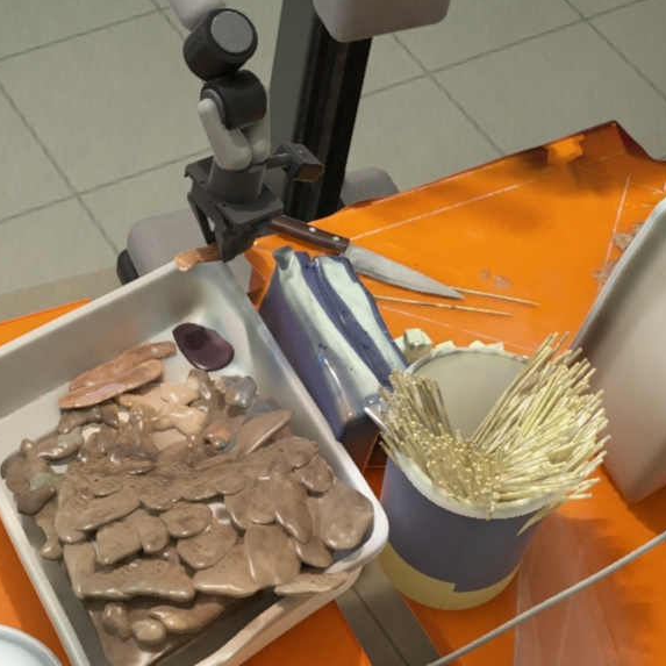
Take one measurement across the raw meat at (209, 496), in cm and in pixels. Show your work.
Real size: about 29.7 cm
Edge pixels: (58, 561), (319, 449)
Apparent size = sqrt((319 - 58)^2 + (561 - 449)^2) = 284 px
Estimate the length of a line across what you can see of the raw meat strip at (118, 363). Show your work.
Real size: about 13.2 cm
Edge pixels: (70, 382), (174, 342)
Apparent size = sqrt((174 - 70)^2 + (382 - 342)^2) = 111 px
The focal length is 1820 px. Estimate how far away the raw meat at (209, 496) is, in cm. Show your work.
Depth = focal length * real size / apparent size = 1820 * 29.7 / 284 = 190.3 cm
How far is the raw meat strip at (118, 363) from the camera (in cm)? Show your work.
Depth = focal length * real size / apparent size = 1820 * 13.2 / 111 = 216.4 cm
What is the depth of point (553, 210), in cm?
226.5
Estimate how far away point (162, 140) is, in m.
3.347
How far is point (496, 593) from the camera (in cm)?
189.1
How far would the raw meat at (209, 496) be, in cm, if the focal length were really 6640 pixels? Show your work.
Depth = focal length * real size / apparent size = 6640 * 29.7 / 284 = 694.4 cm
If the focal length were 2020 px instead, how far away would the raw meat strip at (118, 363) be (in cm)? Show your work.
Depth = focal length * real size / apparent size = 2020 * 13.2 / 111 = 240.2 cm
